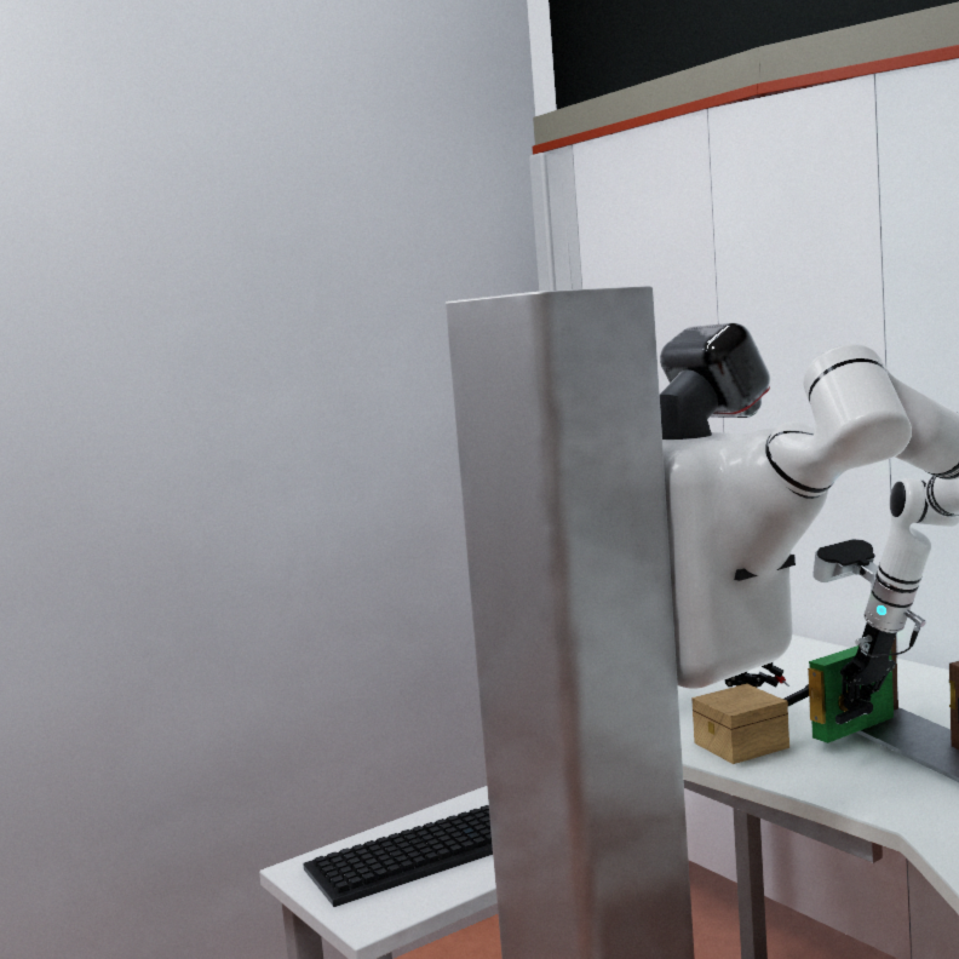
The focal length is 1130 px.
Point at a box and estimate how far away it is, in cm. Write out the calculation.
Pixel: (731, 712)
Edge pixels: (694, 726), (787, 721)
Span in the image = √((787 − 694)² + (726 − 721)²) = 93 px
Actual span ≈ 13.8 cm
Depth = focal length × actual span ÷ span in the image = 1130 × 13.8 ÷ 93 = 167.7 cm
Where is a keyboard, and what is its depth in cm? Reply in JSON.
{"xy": [465, 836], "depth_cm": 168.1}
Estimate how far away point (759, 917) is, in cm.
231.9
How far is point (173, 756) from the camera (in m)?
2.21
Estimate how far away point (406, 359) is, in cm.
245.6
